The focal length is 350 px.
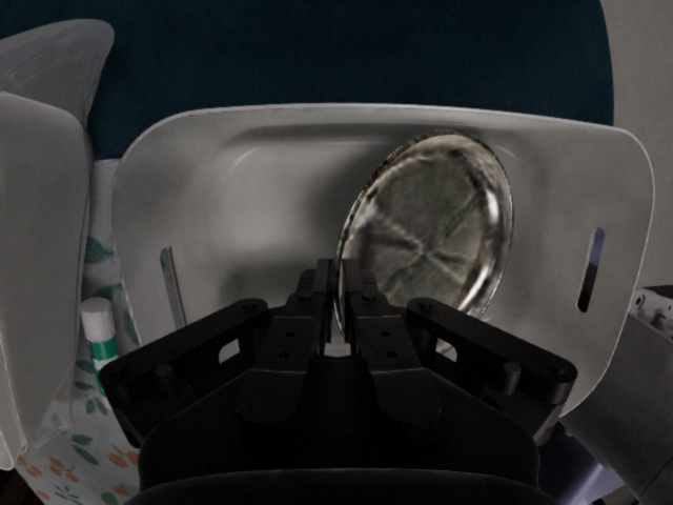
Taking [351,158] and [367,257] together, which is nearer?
[367,257]

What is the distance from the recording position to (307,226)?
0.209 meters

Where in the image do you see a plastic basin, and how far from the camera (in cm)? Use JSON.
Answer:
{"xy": [19, 416], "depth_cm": 13.2}

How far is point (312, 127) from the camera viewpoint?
7.17 inches

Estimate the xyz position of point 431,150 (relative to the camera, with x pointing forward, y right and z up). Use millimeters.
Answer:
(171, 49, 53)

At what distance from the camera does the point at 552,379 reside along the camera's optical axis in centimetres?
7.0

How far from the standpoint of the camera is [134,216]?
0.117 m

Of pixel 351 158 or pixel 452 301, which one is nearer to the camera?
pixel 351 158

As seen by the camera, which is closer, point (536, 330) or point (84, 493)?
point (536, 330)

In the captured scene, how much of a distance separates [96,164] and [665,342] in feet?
1.457

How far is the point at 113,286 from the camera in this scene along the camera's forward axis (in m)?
0.211

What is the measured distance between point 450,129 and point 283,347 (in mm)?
132

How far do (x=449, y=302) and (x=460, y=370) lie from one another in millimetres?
131

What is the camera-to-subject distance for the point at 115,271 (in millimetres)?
208

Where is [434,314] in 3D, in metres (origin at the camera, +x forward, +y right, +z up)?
(0.104, 0.031, -0.019)

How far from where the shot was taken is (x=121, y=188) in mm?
104

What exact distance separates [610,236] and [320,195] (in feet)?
0.561

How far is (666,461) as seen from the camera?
0.134m
